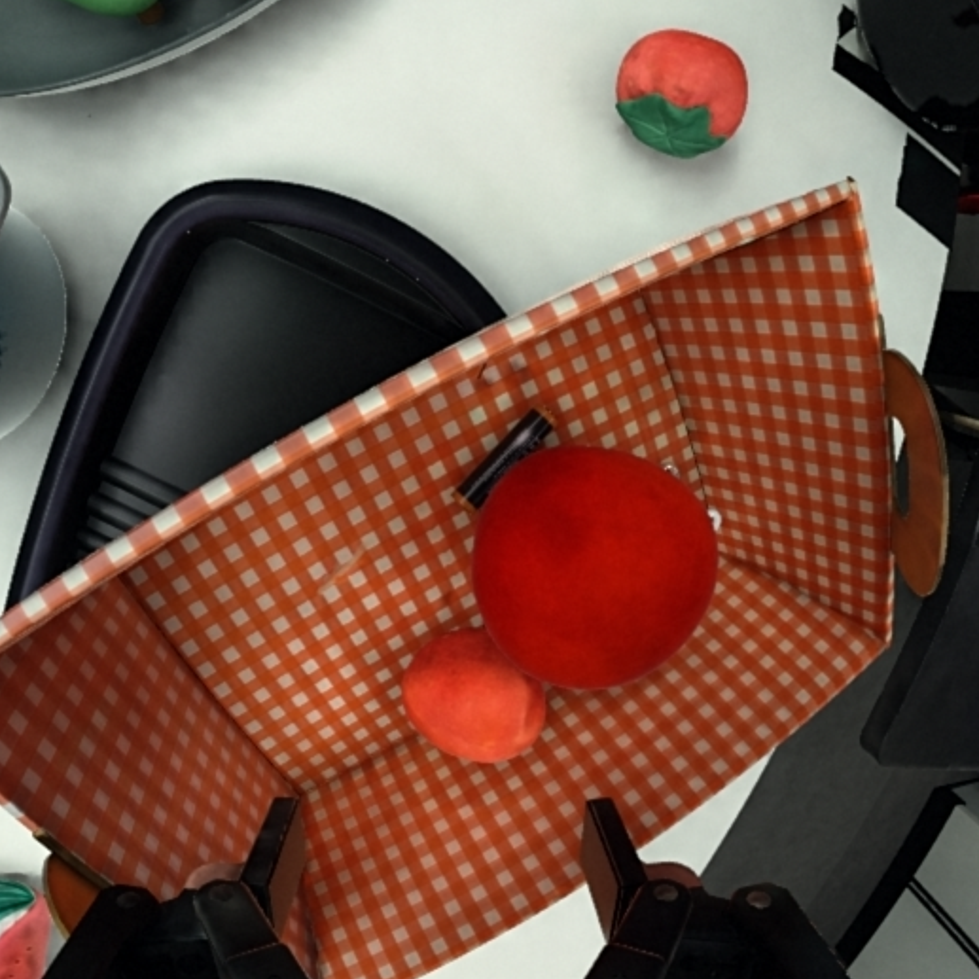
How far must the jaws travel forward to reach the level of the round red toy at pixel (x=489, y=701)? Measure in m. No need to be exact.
0.05 metres.
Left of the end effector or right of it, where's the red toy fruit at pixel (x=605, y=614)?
Right.
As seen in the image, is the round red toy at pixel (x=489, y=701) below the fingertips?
Nope.
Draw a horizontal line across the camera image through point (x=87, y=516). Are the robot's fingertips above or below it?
In the camera image, the robot's fingertips are below point (x=87, y=516).
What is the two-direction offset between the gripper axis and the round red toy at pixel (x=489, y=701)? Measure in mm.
You'd move 16 millimetres to the right and 13 millimetres up.
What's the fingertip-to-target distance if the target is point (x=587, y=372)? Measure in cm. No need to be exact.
16 centimetres.
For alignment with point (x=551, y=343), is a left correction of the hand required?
Nope.
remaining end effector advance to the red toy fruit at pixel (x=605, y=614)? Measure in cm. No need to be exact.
1 centimetre.
